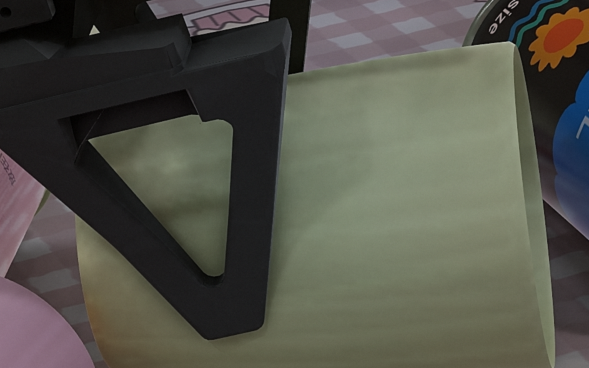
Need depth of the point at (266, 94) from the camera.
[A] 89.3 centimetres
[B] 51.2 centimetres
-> B
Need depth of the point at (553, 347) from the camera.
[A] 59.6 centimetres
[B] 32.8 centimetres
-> A
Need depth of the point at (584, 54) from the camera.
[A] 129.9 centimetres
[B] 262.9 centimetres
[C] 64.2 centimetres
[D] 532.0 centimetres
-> C
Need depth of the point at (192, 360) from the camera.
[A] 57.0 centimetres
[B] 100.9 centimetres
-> A
